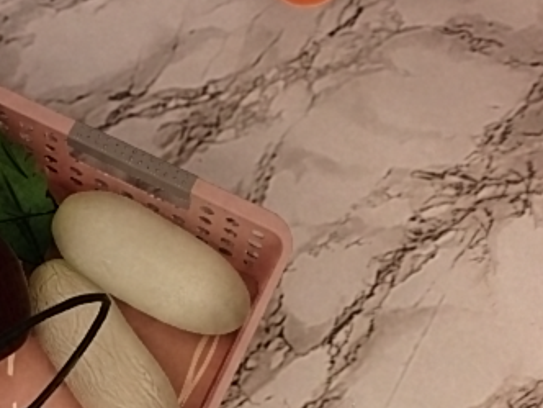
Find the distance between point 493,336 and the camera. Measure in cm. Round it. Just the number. 89
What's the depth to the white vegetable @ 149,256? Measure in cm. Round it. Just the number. 82
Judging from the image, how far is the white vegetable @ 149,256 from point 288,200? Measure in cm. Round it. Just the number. 12
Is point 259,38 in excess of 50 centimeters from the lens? yes
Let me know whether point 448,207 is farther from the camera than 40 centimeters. yes
